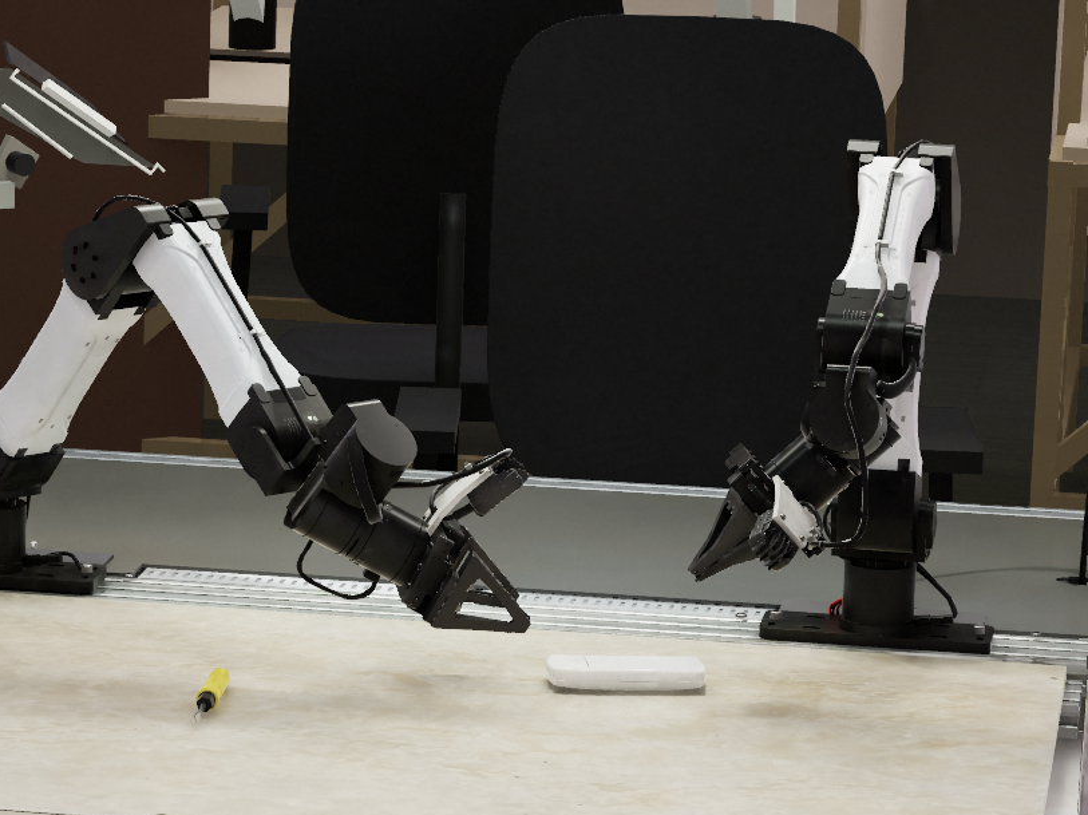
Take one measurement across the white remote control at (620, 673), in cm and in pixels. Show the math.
Actual span ~ 13.2 cm
Edges: (546, 673), (705, 673)
Apparent span = 705 - 546 = 159 px
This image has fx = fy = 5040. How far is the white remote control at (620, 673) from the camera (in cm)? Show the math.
Distance = focal length * actual span / apparent span = 5040 * 13.2 / 159 = 418.4 cm
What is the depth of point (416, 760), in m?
3.944
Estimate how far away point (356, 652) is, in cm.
428.9
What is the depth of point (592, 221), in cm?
586.4
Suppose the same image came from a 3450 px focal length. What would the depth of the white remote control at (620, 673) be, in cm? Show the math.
Distance = focal length * actual span / apparent span = 3450 * 13.2 / 159 = 286.4 cm
